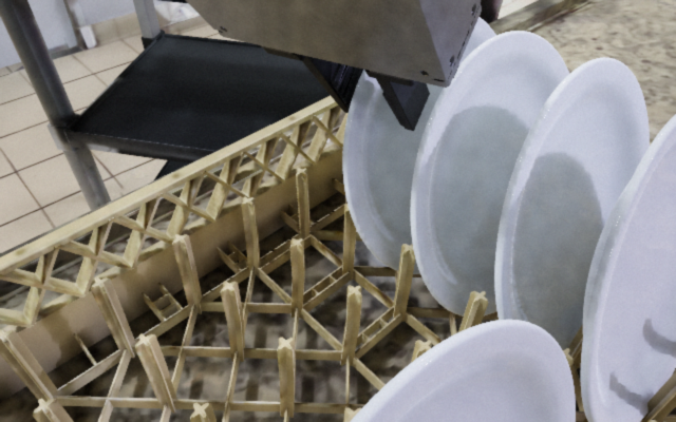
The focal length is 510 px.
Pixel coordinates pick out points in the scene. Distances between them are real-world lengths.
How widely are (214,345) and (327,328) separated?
8.9 cm

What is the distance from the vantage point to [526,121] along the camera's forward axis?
38.8cm

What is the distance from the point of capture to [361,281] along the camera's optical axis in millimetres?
421

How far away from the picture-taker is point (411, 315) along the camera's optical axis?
391 mm

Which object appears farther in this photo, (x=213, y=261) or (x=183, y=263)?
(x=213, y=261)

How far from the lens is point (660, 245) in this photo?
1.072 feet

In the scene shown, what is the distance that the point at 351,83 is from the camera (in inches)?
13.45

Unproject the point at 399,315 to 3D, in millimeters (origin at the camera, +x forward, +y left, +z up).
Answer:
(392, -47, -80)

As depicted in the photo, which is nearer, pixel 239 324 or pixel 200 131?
pixel 239 324

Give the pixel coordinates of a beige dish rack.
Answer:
(300, 191)

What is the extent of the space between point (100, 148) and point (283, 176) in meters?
0.836

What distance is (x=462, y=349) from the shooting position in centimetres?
16.8

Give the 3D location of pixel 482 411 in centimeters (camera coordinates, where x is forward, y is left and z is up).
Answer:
(21.5, -6.0, -8.4)

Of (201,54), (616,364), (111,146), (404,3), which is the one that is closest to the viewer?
(404,3)

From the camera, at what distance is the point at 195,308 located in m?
0.398

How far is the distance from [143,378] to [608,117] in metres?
0.379

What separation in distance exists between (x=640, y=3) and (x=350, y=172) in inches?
33.15

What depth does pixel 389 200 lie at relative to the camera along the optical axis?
1.263 ft
